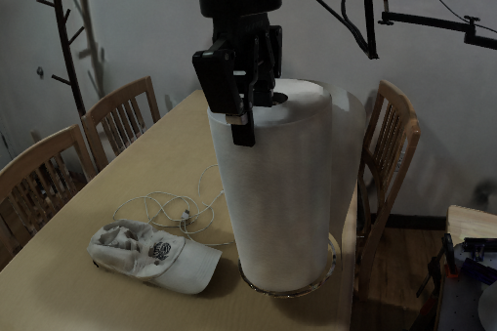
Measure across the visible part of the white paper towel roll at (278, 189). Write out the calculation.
True size ~ 16.3 cm
Edges: (226, 200), (358, 173)
Size in pixels = sqrt((358 - 226)**2 + (200 - 173)**2) = 135 px
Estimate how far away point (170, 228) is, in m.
0.654
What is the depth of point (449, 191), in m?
1.431
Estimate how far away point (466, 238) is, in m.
0.562
